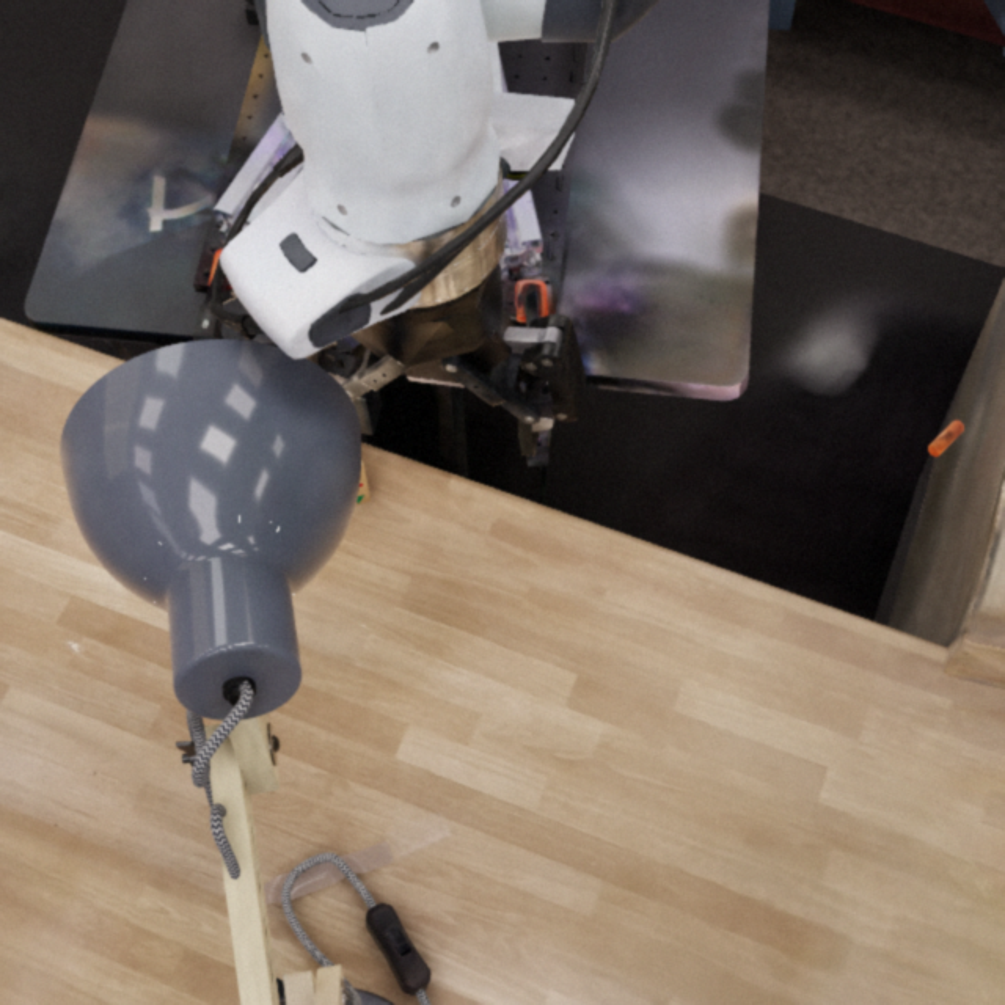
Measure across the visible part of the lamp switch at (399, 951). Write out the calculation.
Real size ≈ 6.3 cm
Edges: (373, 906), (421, 989)
Apparent size = √((421 - 373)² + (989 - 906)²) = 96 px
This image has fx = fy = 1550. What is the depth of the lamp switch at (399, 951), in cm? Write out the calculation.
Distance from the camera = focal length · real size / apparent size = 1550 · 6.3 / 96 = 101.7 cm
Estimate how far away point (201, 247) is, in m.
1.32
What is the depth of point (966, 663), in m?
1.10
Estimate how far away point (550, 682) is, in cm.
112.3
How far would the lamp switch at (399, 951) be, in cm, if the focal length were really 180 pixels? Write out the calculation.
Distance from the camera = focal length · real size / apparent size = 180 · 6.3 / 96 = 11.8 cm
